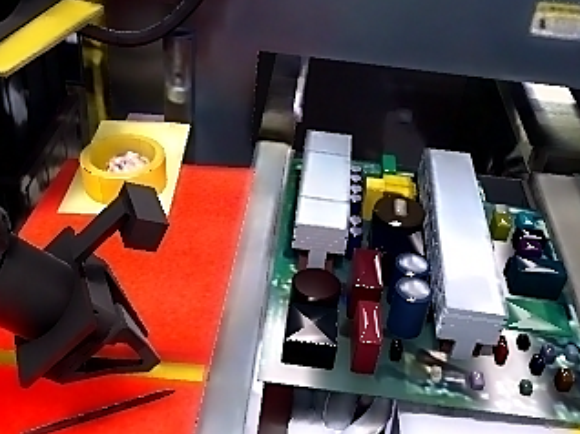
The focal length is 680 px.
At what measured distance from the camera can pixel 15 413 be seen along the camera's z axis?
555mm

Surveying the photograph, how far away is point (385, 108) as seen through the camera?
6.347 feet

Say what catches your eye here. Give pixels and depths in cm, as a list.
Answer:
- green circuit board (365, 314): 63.0 cm

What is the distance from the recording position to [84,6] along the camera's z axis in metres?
0.676

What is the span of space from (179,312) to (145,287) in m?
0.052

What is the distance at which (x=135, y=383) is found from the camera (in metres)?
0.584

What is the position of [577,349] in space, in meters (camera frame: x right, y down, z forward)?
(0.285, 0.132, 0.681)

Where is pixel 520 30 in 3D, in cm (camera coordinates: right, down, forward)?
(28.6, -23.1, 86.4)

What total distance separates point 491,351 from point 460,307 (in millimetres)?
82

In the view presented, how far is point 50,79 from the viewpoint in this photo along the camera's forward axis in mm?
2016

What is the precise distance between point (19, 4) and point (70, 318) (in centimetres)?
37.3

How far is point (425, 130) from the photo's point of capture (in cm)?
196.6

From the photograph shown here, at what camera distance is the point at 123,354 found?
0.610 metres

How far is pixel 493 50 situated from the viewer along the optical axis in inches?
34.69

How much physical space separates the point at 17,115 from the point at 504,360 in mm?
1517
